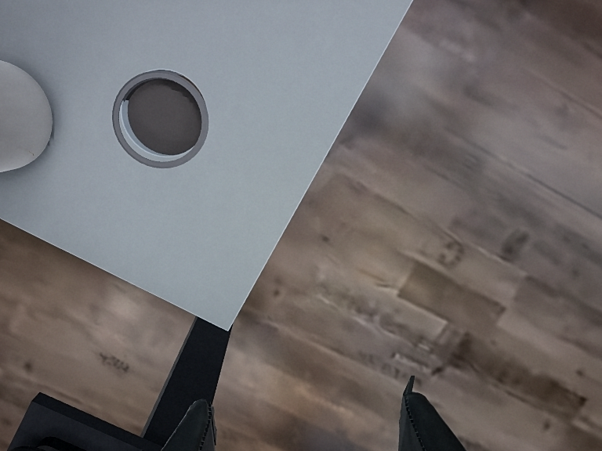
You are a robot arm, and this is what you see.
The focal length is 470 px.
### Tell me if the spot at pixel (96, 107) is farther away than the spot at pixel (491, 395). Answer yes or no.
No

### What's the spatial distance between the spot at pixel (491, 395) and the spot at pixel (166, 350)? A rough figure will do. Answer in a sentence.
The Euclidean distance from the spot at pixel (491, 395) to the spot at pixel (166, 350) measures 33 inches.

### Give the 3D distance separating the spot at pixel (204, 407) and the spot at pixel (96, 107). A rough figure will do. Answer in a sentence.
The actual distance between the spot at pixel (204, 407) and the spot at pixel (96, 107) is close to 11 inches.

